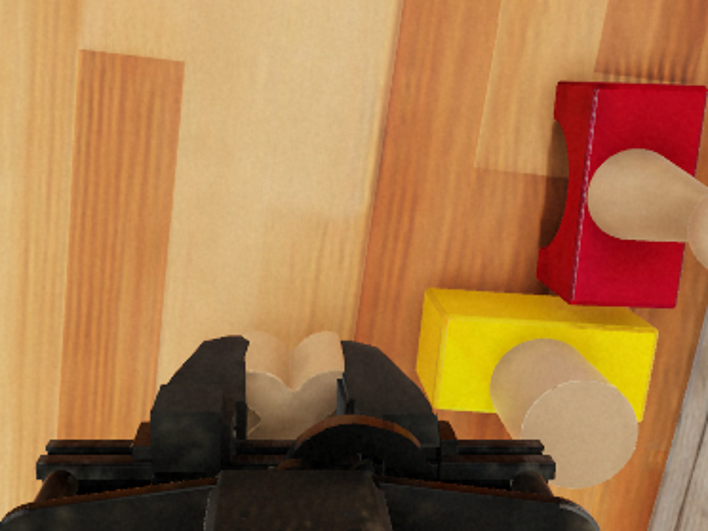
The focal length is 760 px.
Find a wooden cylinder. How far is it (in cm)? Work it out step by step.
Location: (602, 423)
Edge pixels: (502, 356), (618, 471)
Size in pixels = √((618 - 502)² + (471 - 356)²) = 163 px
Real size ≈ 4.0 cm
Depth = focal length · real size / size in pixels = 760 · 4.0 / 163 = 18.7 cm
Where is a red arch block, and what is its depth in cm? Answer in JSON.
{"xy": [613, 265], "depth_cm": 20.6}
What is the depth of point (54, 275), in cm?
23.9
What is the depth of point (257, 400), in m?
0.170
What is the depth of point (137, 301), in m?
0.240
